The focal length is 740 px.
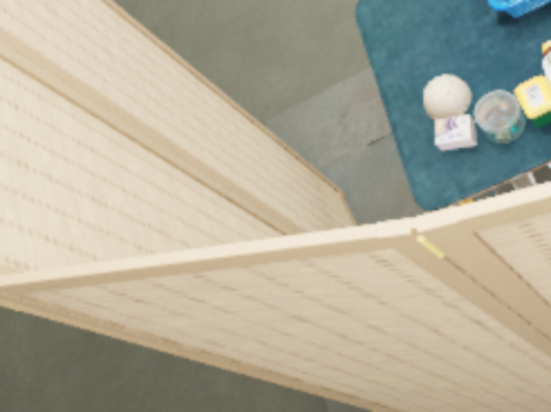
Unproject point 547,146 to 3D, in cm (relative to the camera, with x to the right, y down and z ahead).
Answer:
(59.6, -12.9, 156.3)

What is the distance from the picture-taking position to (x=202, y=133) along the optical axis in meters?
1.790

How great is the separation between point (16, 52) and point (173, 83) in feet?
2.082

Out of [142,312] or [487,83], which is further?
[487,83]

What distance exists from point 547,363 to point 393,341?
30.4 cm

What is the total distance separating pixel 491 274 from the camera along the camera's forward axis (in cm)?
68.3

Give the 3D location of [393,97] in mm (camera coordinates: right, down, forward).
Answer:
(297, -274, 1824)

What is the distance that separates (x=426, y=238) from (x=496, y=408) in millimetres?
1222

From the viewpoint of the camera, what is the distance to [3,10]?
50.20 inches

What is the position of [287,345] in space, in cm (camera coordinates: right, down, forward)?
(1.9, 19.8, 107.4)

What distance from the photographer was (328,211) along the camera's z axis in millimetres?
2402

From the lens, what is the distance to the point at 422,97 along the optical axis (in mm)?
1778

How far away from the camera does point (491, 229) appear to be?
0.596 m

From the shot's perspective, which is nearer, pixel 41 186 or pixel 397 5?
pixel 41 186

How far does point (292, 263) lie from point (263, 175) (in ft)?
4.385

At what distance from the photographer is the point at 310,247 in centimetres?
62.7

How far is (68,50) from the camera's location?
140.6 cm

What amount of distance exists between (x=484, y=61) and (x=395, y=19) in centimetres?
30.5

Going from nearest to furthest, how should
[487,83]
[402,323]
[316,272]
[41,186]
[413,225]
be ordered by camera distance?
[413,225] < [316,272] < [402,323] < [41,186] < [487,83]

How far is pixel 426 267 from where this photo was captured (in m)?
0.663

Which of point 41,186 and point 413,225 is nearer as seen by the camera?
point 413,225

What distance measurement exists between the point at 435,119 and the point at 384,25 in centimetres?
34.8

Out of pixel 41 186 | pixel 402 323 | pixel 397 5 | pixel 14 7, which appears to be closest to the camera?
pixel 402 323
